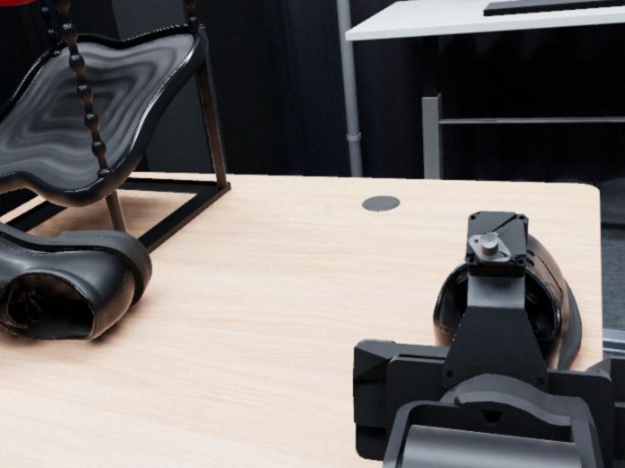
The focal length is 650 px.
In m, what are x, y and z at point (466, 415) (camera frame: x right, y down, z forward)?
(0.062, 0.074, 0.268)

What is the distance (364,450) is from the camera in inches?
14.31

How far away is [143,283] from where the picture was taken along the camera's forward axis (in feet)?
2.069

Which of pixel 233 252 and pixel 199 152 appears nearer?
pixel 233 252

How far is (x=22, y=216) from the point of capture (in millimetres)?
908

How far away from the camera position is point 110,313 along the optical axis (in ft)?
1.918

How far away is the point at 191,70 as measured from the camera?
798 mm

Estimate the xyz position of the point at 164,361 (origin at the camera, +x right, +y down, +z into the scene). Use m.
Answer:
(-0.132, 0.113, 0.562)

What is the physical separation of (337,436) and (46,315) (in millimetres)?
343

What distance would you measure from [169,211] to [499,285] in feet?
2.105

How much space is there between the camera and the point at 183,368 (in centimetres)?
55.0

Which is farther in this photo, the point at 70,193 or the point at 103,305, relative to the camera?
the point at 70,193

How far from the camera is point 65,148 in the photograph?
76.2 cm

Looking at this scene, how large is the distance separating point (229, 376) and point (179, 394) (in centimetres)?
4.3

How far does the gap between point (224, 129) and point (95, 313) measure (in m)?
1.731

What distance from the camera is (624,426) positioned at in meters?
0.319

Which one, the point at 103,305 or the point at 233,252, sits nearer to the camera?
the point at 103,305
